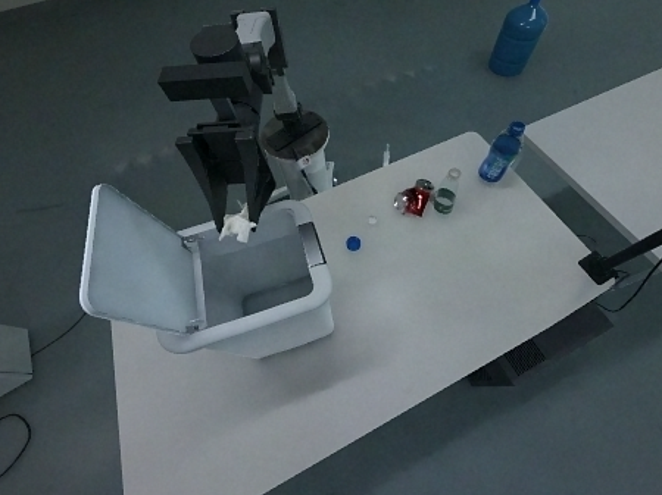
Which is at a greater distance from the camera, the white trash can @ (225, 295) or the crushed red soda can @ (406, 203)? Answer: crushed red soda can
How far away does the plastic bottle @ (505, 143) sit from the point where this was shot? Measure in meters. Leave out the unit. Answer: 0.726
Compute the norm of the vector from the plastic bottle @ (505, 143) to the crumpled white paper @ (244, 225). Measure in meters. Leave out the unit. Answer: 0.693
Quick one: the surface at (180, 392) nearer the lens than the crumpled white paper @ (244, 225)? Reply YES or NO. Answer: NO
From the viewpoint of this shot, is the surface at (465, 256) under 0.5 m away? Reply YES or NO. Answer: NO
